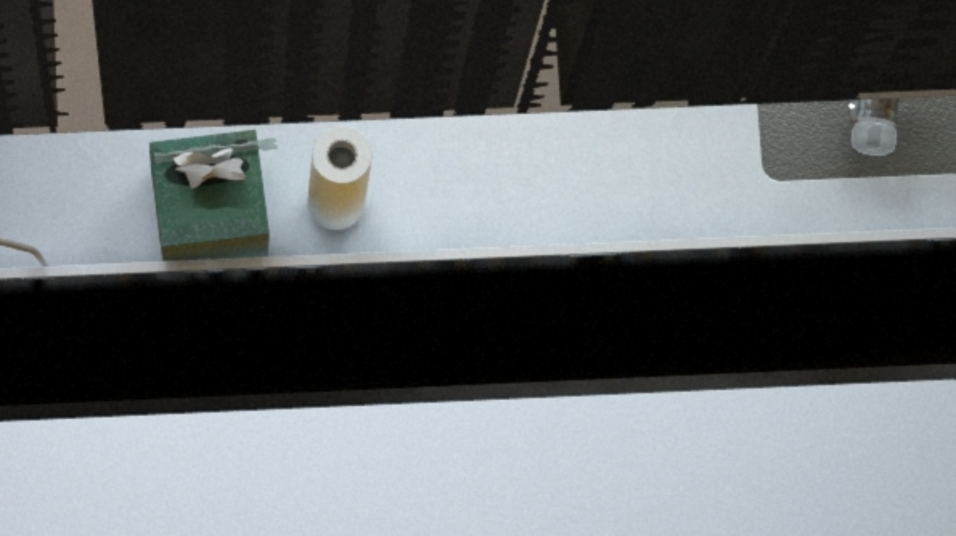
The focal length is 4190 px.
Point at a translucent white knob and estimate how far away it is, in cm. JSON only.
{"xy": [884, 143], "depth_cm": 456.8}
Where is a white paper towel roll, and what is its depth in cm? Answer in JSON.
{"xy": [336, 145], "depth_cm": 441.5}
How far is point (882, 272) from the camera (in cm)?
474.0
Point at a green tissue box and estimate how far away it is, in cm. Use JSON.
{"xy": [203, 172], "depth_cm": 446.3}
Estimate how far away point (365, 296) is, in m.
4.725
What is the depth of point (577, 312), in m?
4.879
